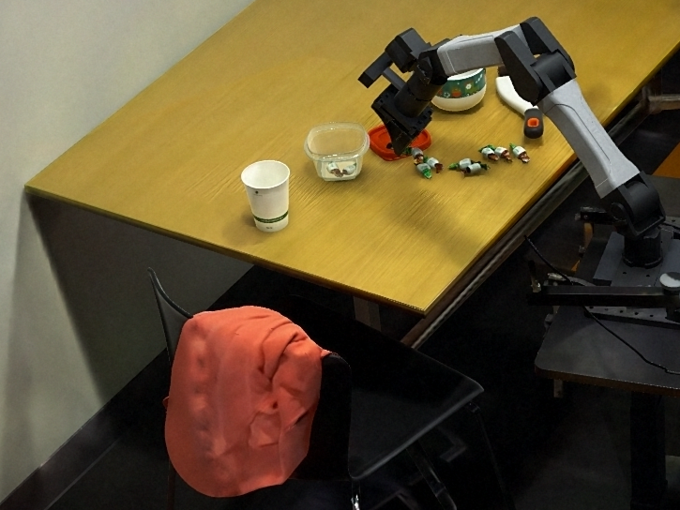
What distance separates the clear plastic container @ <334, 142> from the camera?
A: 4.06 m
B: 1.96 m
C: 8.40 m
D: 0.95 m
A: 4.06 m
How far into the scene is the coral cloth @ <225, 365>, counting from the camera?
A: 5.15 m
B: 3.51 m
B: 3.51 m
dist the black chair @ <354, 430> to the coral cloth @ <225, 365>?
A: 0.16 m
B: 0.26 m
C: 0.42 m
C: 0.42 m
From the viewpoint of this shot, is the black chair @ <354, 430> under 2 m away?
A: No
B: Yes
A: No
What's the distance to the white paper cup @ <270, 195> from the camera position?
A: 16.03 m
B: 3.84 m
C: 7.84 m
B: 3.84 m
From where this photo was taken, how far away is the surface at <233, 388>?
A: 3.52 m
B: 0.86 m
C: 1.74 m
A: 3.52 m
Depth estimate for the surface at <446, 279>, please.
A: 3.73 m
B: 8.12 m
A: 3.73 m
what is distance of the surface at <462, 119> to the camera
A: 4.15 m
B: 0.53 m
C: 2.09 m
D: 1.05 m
A: 4.15 m
